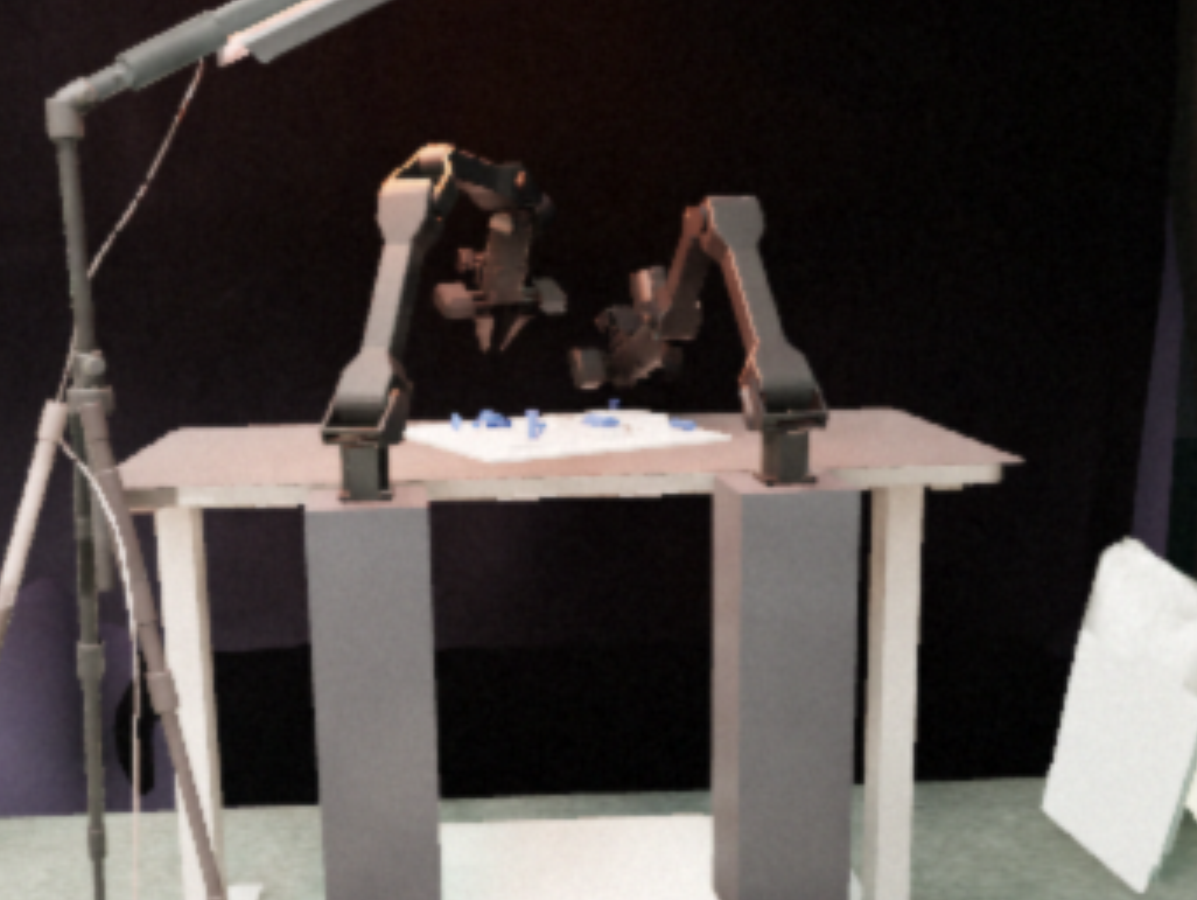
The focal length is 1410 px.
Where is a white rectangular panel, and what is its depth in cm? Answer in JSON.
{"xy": [1128, 793], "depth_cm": 253.3}
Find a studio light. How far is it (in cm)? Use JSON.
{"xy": [309, 12], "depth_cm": 169.8}
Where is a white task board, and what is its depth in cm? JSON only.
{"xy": [649, 435], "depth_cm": 205.9}
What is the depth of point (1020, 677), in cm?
294.3
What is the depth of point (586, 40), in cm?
252.4
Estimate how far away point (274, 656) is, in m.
2.885
